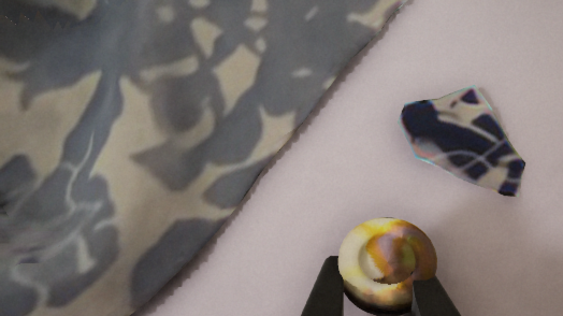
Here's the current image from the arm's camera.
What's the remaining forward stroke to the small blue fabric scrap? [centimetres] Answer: 4.0 centimeters
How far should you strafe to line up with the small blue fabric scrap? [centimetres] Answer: Right 2.3 centimeters
